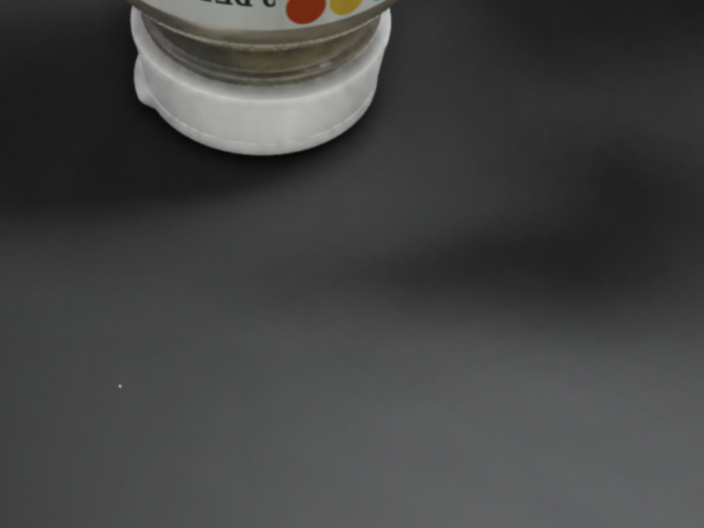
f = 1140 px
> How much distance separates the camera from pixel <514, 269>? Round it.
About 17 centimeters
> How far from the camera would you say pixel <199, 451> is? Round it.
About 14 centimeters
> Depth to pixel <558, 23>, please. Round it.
About 20 centimeters
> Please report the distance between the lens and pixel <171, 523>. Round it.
About 14 centimeters
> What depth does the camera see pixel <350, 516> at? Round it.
About 14 centimeters
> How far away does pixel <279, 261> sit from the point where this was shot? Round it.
About 16 centimeters
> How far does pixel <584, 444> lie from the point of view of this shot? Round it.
About 15 centimeters
